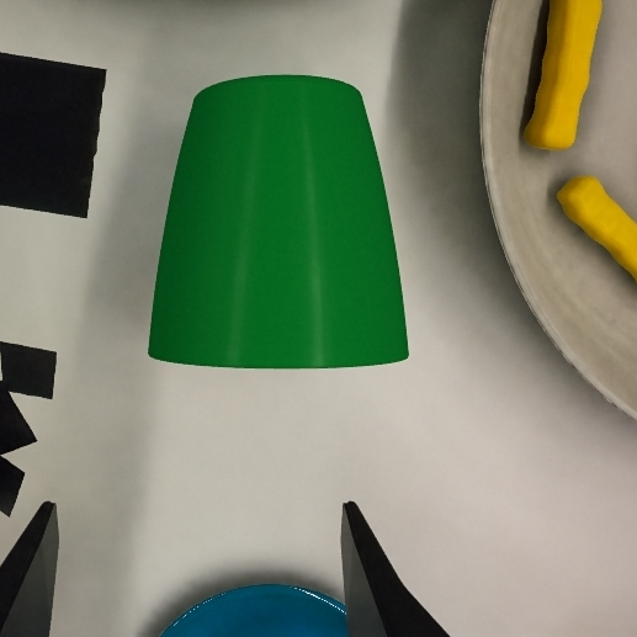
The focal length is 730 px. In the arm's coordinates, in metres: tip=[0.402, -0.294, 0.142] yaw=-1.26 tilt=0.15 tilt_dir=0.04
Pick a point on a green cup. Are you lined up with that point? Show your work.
Green cup: at (288, 296)
Where the gripper would land: (197, 391)
Error right in the picture ≈ 0.023 m
Error up in the picture ≈ 0.051 m
Picture right, in the arm's axes = (cos(yaw), sin(yaw)) = (cos(-1.26), sin(-1.26)) = (0.306, -0.952)
Picture up, in the arm's axes = (-sin(yaw), cos(yaw)) = (0.952, 0.306)
Move = error right × picture right + error up × picture up = 0.023 × (0.306, -0.952) + 0.051 × (0.952, 0.306) = (0.056, -0.006) m
New position = tip + move = (0.402, -0.294) + (0.056, -0.006) = (0.458, -0.300) m
Length of the move = √(0.056² + (-0.006)²) = 0.056 m
Lined up (within 0.02 m)? 0.056 ≥ 0.02, so no
